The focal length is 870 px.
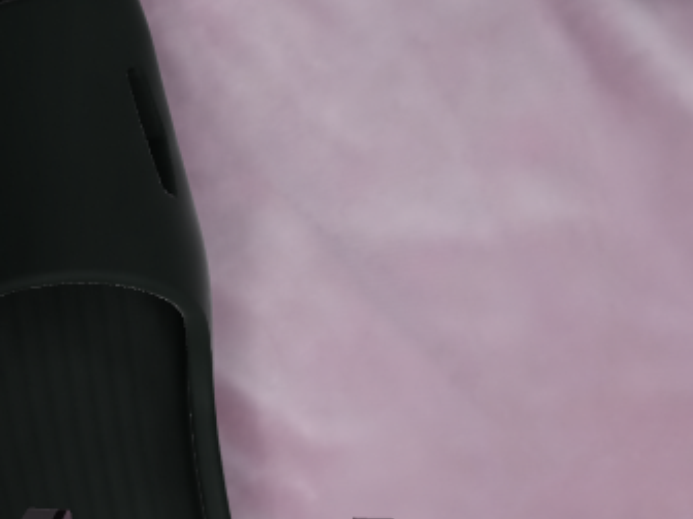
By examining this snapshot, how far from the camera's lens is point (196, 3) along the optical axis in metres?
0.290

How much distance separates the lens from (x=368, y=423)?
30.1cm

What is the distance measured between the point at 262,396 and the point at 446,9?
14.6 centimetres

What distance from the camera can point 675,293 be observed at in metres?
0.313

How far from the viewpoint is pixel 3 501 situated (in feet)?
0.902

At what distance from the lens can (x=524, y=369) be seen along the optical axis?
0.307 metres

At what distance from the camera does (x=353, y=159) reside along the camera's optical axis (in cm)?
29.8

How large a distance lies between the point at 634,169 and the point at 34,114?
200 mm

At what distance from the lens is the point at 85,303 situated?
0.898ft

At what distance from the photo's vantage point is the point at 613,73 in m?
0.308

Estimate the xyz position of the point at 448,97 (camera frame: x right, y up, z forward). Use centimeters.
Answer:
(3.4, 5.5, 30.2)

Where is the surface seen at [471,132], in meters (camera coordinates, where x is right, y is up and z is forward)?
(0.042, 0.043, 0.303)

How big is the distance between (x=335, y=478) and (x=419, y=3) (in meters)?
0.165

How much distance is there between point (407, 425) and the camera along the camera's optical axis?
0.992 ft

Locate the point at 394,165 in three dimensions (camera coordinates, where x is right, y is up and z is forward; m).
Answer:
(0.016, 0.032, 0.300)
